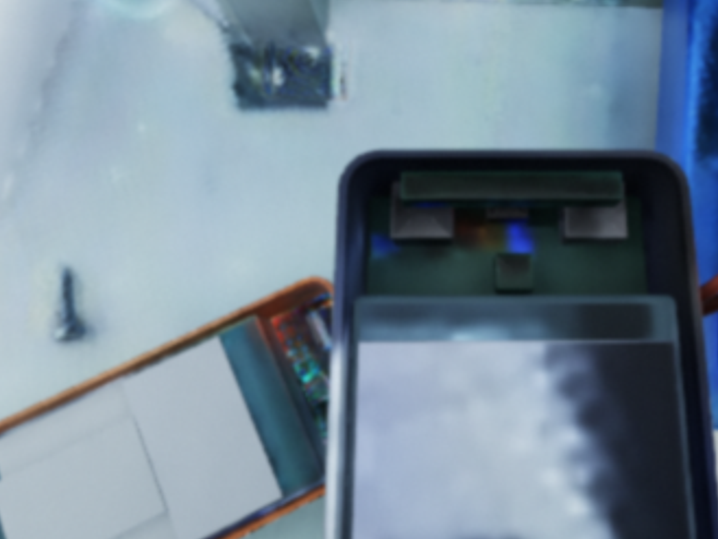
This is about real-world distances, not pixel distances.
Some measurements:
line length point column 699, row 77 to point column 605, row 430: 14cm
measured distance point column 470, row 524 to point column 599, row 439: 3cm
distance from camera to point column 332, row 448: 9cm
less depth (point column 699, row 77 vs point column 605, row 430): point column 605, row 430
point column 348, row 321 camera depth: 10cm
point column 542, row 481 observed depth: 9cm
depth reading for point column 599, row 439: 9cm
